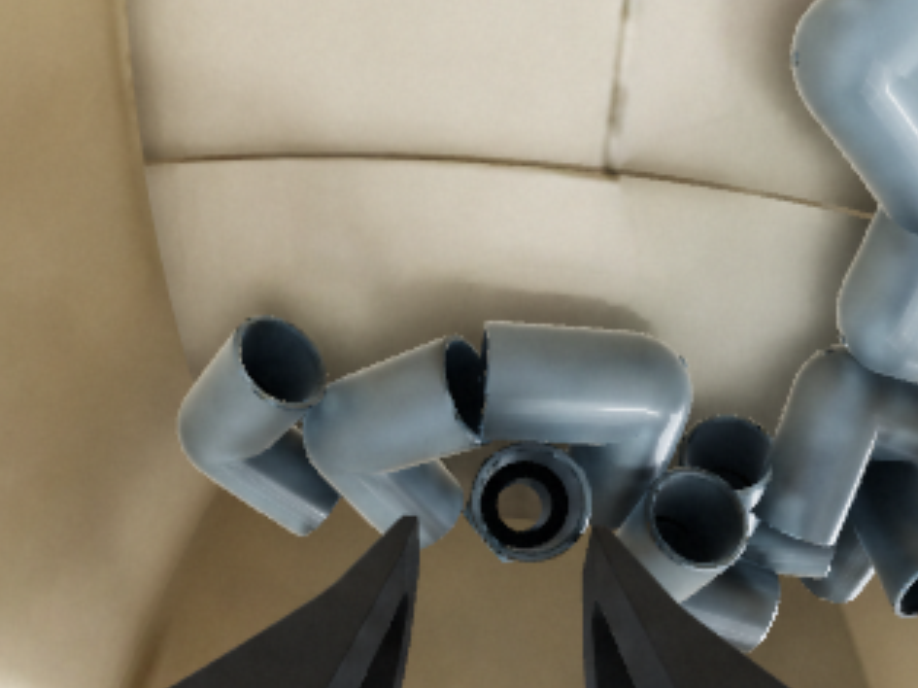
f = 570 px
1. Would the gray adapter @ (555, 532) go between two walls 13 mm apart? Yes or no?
No.
